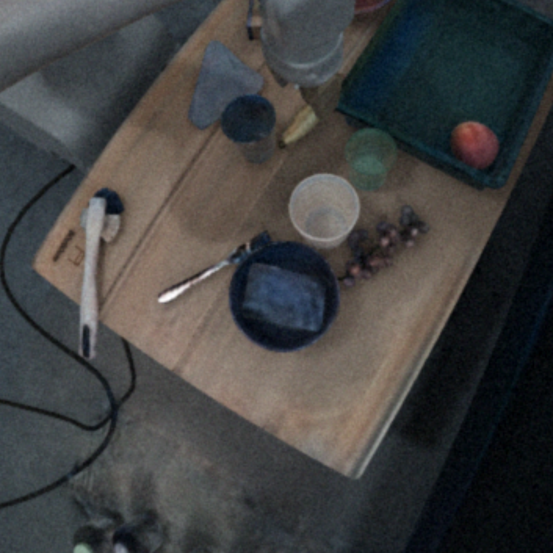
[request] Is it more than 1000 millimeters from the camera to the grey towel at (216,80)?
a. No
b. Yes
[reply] a.
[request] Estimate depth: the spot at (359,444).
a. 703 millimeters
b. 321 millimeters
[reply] a.
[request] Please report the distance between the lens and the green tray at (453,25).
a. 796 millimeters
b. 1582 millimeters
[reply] a.
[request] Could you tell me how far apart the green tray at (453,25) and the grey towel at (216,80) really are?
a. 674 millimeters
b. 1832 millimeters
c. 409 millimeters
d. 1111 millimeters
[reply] c.
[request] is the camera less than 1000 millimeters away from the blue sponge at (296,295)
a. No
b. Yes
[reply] b.
